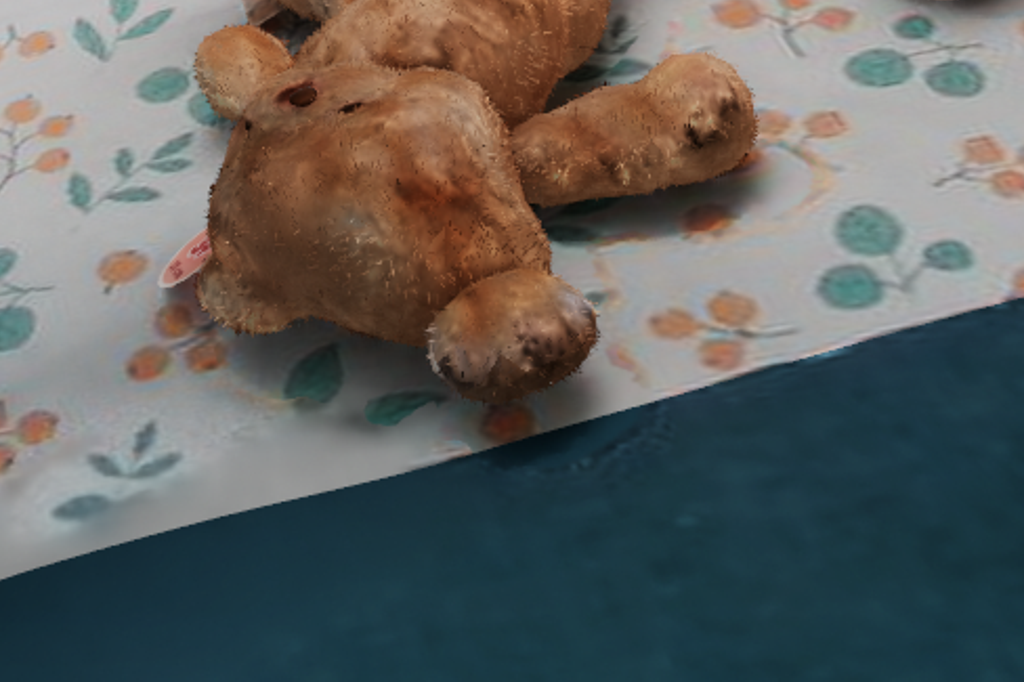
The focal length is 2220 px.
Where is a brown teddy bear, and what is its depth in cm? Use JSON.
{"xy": [429, 89], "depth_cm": 98.5}
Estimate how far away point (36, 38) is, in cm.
124.4
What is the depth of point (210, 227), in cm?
99.4
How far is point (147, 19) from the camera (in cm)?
124.8
